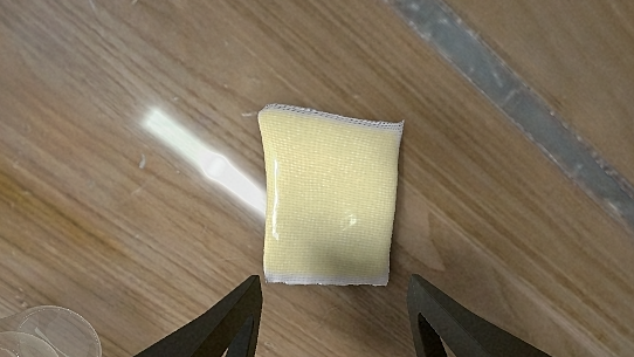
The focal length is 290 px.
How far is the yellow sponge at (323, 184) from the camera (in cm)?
16.7
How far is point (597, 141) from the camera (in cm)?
17.3
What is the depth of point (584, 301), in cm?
19.2
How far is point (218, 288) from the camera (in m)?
0.19
